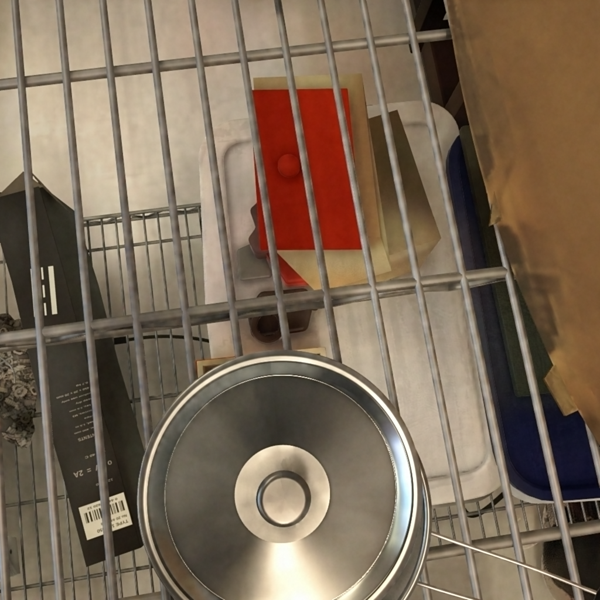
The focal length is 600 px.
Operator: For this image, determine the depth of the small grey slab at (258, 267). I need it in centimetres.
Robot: 68.7 centimetres.
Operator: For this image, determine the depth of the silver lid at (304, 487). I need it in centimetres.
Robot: 20.0 centimetres.
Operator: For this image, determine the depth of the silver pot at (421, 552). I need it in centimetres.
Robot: 21.1 centimetres.
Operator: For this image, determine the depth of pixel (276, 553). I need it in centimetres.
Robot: 20.7 centimetres.
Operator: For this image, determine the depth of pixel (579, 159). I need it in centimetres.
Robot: 23.9 centimetres.
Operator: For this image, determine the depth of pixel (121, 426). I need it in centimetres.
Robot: 74.8 centimetres.
